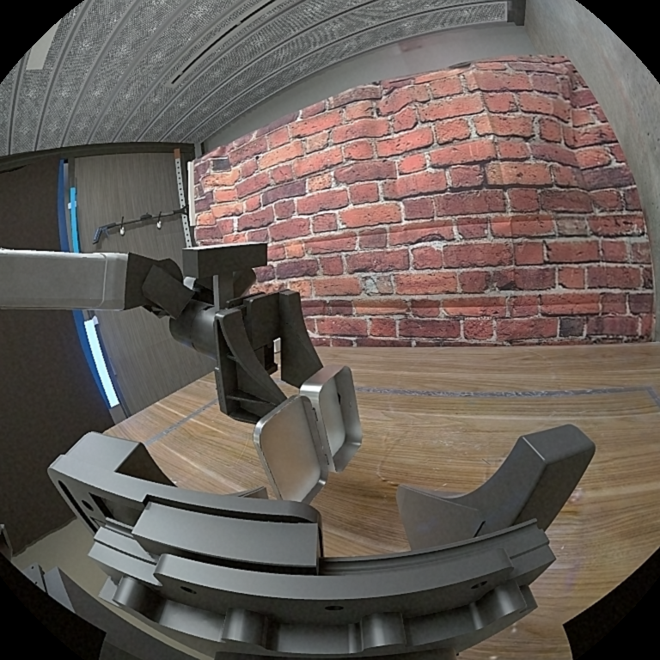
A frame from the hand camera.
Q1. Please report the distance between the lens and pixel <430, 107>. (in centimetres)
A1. 56.4

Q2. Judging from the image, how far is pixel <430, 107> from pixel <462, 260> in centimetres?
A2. 43.7

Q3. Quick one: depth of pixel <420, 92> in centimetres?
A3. 55.7

